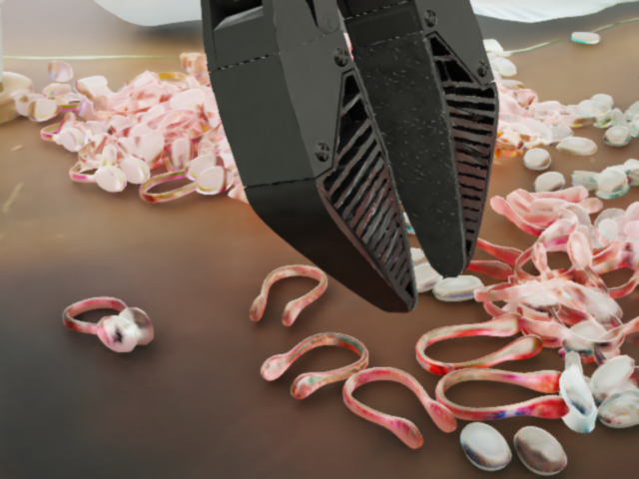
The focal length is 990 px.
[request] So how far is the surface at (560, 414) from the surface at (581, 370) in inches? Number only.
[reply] 0.7
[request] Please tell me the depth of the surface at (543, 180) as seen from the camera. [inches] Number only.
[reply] 16.3
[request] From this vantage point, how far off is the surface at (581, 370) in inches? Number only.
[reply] 11.5
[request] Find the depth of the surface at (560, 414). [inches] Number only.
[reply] 11.0
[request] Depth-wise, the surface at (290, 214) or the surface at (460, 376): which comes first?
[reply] surface at (290, 214)
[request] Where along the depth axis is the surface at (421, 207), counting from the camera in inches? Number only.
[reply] 11.2
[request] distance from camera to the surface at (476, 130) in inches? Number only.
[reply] 11.1
